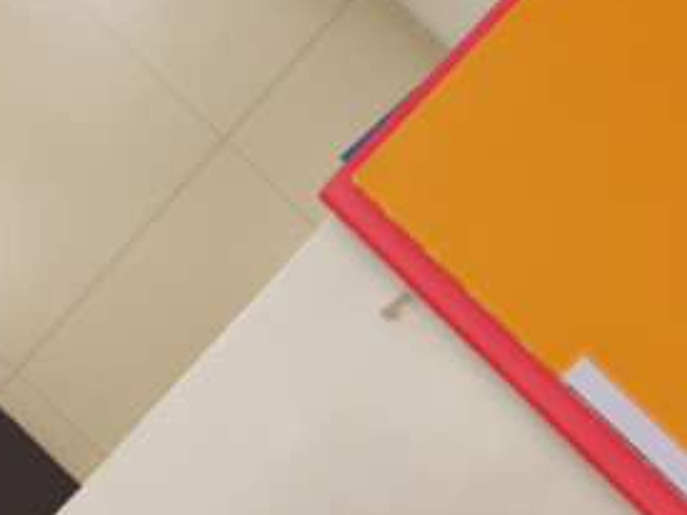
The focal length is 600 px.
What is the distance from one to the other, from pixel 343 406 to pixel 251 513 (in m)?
0.092

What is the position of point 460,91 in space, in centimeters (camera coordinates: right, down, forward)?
(7.4, -9.3, 34.0)

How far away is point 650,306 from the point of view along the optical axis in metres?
0.305

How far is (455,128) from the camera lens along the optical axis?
33.9 cm

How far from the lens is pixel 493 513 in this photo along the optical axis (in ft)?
1.137

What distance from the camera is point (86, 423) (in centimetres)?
123.5

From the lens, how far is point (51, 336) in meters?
1.261

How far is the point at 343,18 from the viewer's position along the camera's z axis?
1.152 meters

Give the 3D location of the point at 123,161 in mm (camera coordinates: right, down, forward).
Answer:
(-381, -173, 1243)

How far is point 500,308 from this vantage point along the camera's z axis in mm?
324

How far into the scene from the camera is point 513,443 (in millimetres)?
346

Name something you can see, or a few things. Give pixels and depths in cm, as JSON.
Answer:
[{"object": "red folder", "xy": [463, 323], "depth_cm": 34.2}]
